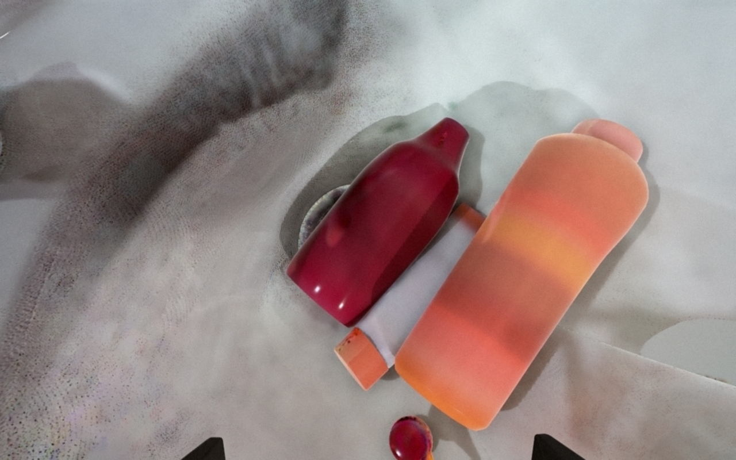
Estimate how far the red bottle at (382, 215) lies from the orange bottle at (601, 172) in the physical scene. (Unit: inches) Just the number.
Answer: 5.6
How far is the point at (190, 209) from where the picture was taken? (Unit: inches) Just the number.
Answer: 10.6
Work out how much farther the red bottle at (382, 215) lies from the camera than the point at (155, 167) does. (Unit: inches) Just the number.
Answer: 3.1
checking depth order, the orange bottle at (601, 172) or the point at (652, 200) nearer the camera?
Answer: orange bottle at (601, 172)
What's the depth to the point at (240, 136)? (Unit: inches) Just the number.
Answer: 10.3
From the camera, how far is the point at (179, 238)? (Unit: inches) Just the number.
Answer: 10.7
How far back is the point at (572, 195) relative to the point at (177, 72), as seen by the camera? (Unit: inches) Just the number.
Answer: 2.0
